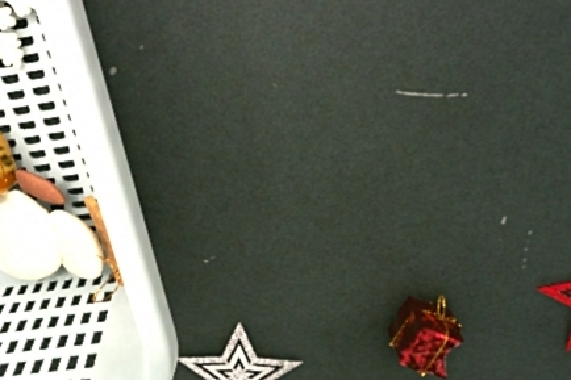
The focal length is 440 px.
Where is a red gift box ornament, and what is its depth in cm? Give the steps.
Position in the image: (432, 337)
Endpoints: (409, 367), (443, 298)
Size in the image = √((443 − 409)² + (367 − 298)²) = 77 px
True size ≈ 5.1 cm
Depth = focal length × true size ÷ size in the image = 440 × 5.1 ÷ 77 = 29.1 cm
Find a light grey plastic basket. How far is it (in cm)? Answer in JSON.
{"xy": [119, 370], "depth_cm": 23.1}
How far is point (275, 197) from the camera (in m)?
0.284
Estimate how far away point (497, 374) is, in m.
0.332
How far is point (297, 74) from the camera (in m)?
0.253
